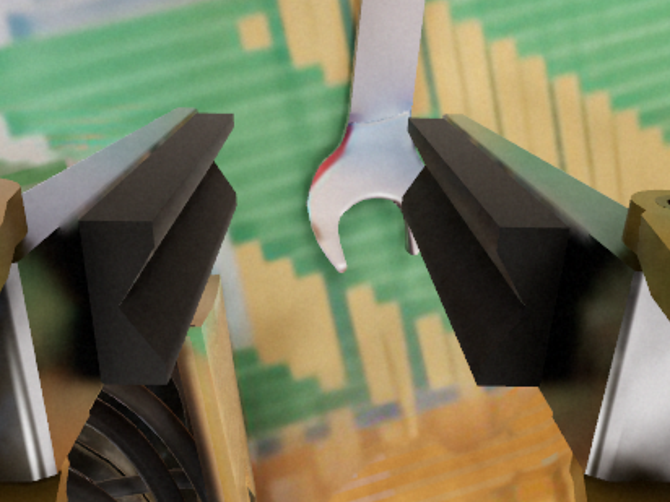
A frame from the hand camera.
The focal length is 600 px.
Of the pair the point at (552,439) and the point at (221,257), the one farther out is the point at (552,439).
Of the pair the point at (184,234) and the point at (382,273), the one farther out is the point at (382,273).
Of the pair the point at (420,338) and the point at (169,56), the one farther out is the point at (420,338).
